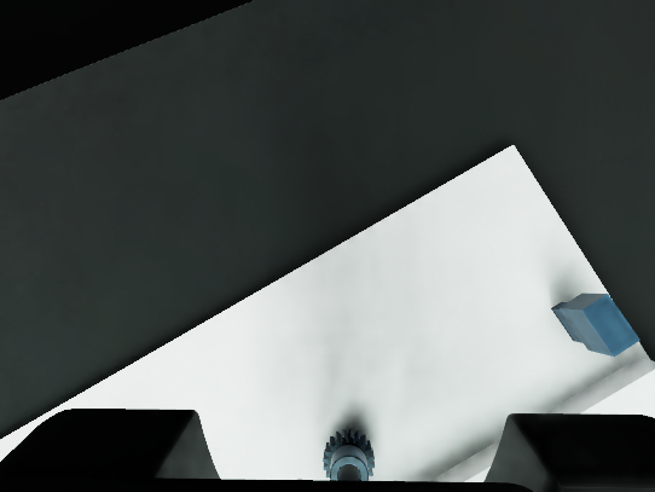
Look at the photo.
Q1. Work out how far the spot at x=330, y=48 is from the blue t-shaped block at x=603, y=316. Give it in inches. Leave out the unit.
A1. 6.8

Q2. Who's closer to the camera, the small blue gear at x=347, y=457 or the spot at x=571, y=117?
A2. small blue gear at x=347, y=457

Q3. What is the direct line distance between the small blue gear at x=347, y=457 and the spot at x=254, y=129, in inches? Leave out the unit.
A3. 6.1

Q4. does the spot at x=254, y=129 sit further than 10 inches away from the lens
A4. no

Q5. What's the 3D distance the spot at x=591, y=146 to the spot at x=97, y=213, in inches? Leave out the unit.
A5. 9.7

